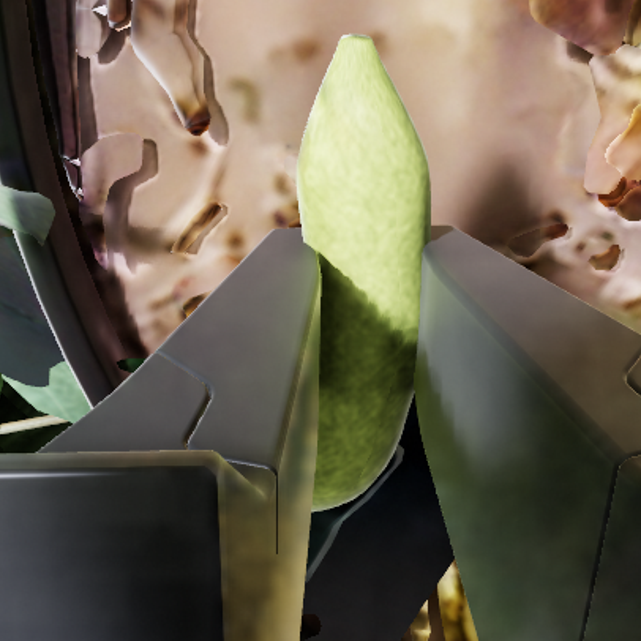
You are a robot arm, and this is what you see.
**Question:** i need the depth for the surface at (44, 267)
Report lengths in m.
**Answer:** Roughly 0.127 m from the viewpoint.

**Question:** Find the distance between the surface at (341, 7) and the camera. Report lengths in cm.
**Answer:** 12.2 cm or so.

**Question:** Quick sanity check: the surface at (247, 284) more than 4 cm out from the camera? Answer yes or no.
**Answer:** Yes.

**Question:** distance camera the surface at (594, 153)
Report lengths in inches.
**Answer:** Approximately 5.0 in.

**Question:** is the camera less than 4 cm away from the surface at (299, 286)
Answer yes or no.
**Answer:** No.

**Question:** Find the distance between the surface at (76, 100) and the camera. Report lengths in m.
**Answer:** Its depth is about 0.124 m.

